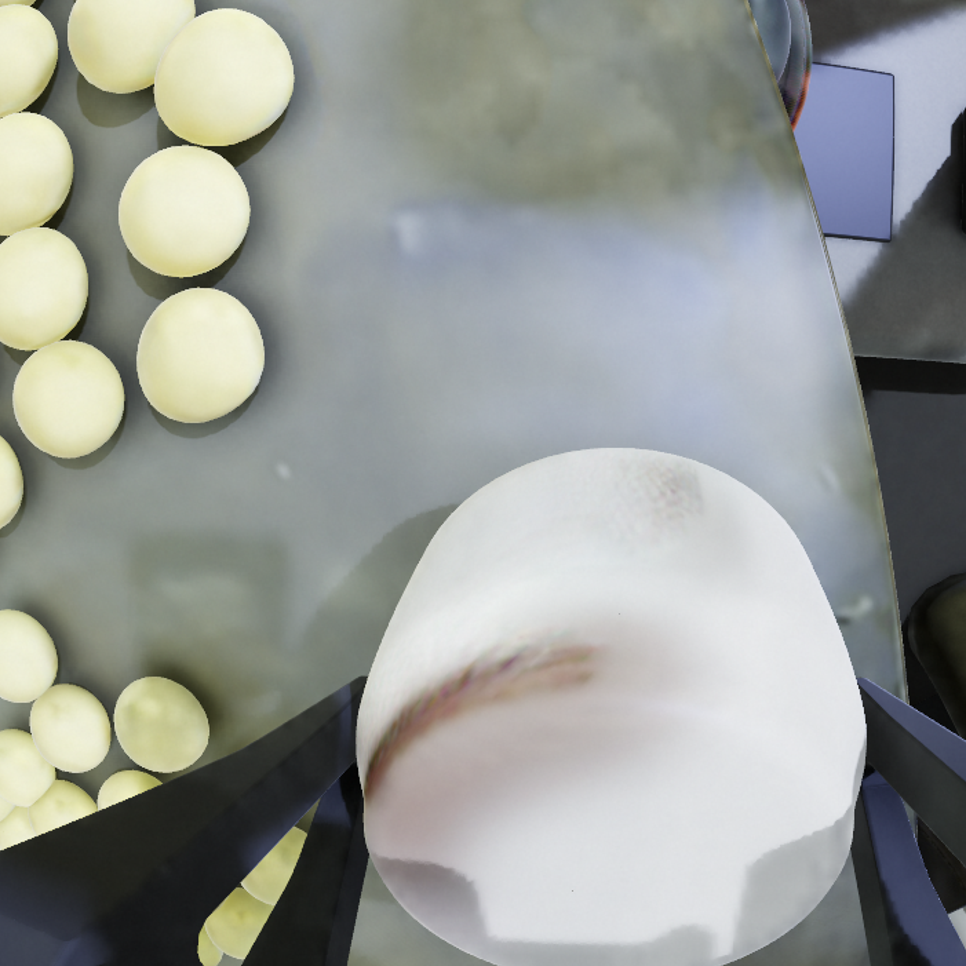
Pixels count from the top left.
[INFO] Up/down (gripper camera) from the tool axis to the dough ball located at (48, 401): Up.
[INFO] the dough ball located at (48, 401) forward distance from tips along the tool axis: 0.050 meters.
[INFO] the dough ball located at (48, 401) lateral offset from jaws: 0.142 meters to the left.
